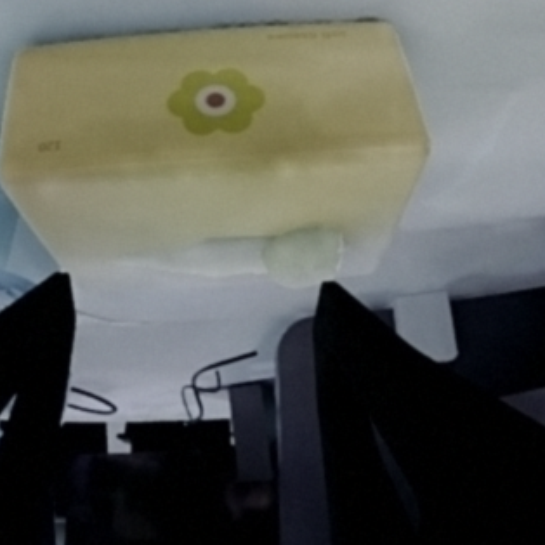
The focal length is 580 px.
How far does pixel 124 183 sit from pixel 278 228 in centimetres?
5.6

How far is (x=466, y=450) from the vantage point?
0.059 m

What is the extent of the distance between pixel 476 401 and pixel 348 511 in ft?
0.128

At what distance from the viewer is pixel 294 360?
1.421 ft

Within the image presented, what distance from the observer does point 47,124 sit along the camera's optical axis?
0.502ft

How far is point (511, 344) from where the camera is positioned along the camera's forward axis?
17.44 inches

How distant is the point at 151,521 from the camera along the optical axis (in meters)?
0.697

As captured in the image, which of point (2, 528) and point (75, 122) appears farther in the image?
point (75, 122)

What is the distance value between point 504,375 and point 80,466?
1.991ft

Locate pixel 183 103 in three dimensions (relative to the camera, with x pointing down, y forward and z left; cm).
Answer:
(-4.8, 15.6, 2.5)

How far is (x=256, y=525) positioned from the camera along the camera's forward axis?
2.096 feet

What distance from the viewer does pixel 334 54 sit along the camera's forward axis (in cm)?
16.4

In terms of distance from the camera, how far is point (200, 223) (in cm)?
18.1

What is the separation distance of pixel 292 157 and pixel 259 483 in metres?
0.580

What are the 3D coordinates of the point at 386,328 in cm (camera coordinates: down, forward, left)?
(0.9, 9.2, -1.8)
